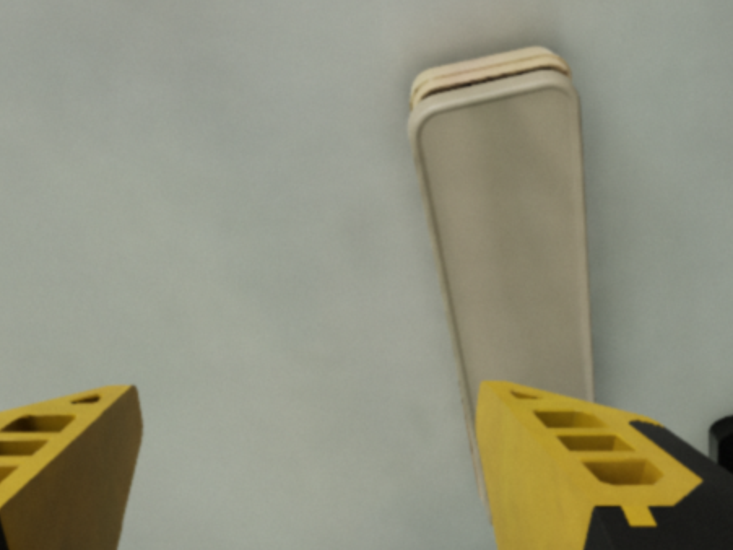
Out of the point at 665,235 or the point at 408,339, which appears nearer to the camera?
the point at 665,235

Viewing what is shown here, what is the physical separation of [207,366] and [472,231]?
5.94 inches

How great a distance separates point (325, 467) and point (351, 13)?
0.790ft

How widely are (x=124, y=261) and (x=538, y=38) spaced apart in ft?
0.606

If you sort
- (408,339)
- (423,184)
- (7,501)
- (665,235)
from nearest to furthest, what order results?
(7,501) → (423,184) → (665,235) → (408,339)

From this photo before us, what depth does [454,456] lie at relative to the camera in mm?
384

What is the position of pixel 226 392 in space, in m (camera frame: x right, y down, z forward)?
(-0.068, 0.057, 0.350)

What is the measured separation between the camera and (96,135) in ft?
0.863

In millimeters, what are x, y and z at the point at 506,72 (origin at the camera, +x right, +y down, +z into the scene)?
(44, -64, 227)

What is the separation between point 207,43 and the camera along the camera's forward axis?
0.243 metres

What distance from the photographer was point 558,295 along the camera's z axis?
0.904 ft

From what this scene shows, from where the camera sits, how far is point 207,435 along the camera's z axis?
369mm

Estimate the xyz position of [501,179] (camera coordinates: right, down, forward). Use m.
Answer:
(0.045, -0.032, 0.243)

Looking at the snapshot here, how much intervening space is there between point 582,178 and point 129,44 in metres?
0.160

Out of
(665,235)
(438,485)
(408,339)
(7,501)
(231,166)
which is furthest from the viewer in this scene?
(438,485)

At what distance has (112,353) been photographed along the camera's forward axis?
1.090 feet

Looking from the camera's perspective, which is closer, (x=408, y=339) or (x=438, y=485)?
(x=408, y=339)

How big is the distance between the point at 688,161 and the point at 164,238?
0.207m

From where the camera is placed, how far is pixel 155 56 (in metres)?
0.245

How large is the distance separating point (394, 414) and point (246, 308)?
97 millimetres

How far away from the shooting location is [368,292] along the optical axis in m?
0.314

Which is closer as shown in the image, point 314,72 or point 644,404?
point 314,72

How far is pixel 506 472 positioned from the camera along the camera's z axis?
5.66 inches
